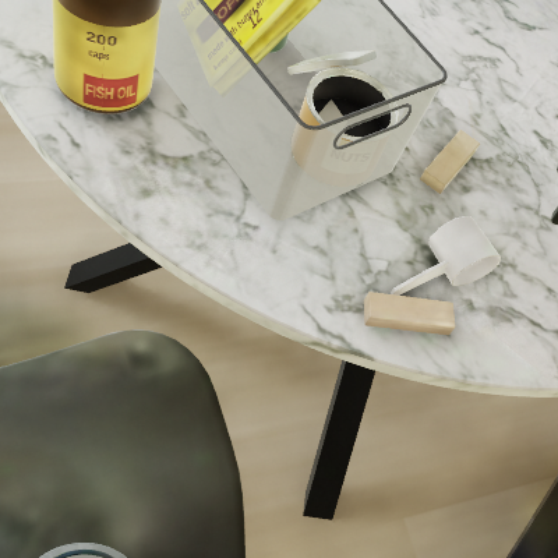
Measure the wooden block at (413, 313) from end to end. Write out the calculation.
Real size ≈ 7.7 cm
Opposite edges: (364, 308), (454, 318)
Apparent size = √((454 - 364)² + (318 - 308)²) = 91 px
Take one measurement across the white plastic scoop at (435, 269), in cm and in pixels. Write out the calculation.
Real size ≈ 8.4 cm
Opposite edges: (406, 291), (485, 235)
Apparent size = √((485 - 406)² + (291 - 235)²) = 97 px
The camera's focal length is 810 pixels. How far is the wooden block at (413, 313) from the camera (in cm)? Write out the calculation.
Distance from the camera = focal length × real size / apparent size = 810 × 7.7 / 91 = 68.5 cm
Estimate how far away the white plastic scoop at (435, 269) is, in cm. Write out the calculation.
Distance from the camera = focal length × real size / apparent size = 810 × 8.4 / 97 = 70.1 cm
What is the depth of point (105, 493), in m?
0.801
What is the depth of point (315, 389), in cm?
145.3
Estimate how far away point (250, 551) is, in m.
1.270
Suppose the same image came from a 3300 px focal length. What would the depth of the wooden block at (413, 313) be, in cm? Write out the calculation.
Distance from the camera = focal length × real size / apparent size = 3300 × 7.7 / 91 = 279.2 cm
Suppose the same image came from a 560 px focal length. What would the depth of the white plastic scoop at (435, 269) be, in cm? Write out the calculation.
Distance from the camera = focal length × real size / apparent size = 560 × 8.4 / 97 = 48.5 cm
